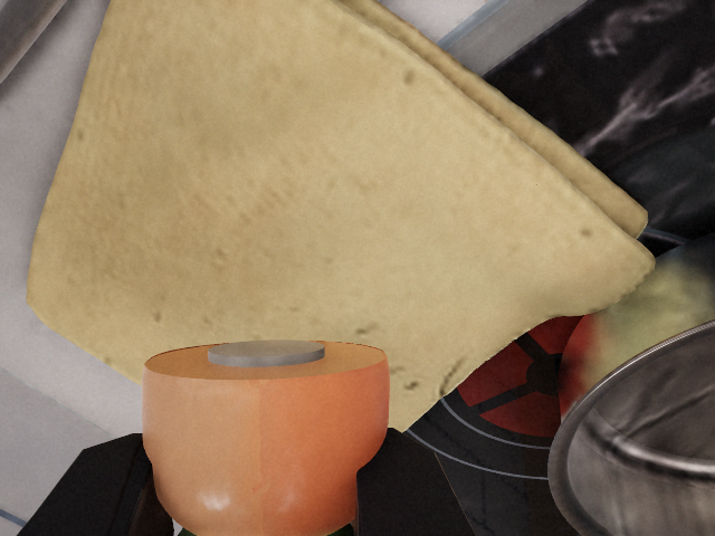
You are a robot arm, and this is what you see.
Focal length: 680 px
What's the distance between pixel (618, 279) and pixel (355, 166) in cm? Answer in a sentence.
Answer:
I get 5.4 cm.
dist pixel (550, 276) to pixel (587, 373) in cm? Tell me briefly.
Answer:
Somewhere around 2.1 cm.
how far is it pixel (527, 40) to pixel (358, 149)
In cm, please. Tell me briefly.
Answer:
Approximately 3.3 cm.
What's the distance to pixel (355, 166) from the camera position in cm? Tell me briefly.
Answer:
Close to 12.4 cm.
camera to pixel (618, 279) distance pls
In cm, please. Answer in a sentence.
Answer:
It's roughly 13.0 cm from the lens.
As seen in the photo, which lies farther from the camera: pixel (550, 276) or pixel (527, 40)? Answer in a sentence.
Answer:
Pixel (550, 276) is deeper.
For this image, determine the depth of pixel (587, 373). In cm, please. Tell me briefly.
Answer:
13.7 cm, roughly.
Check: pixel (287, 159) nearer than 6 cm to camera? Yes or no?
Answer:
No.
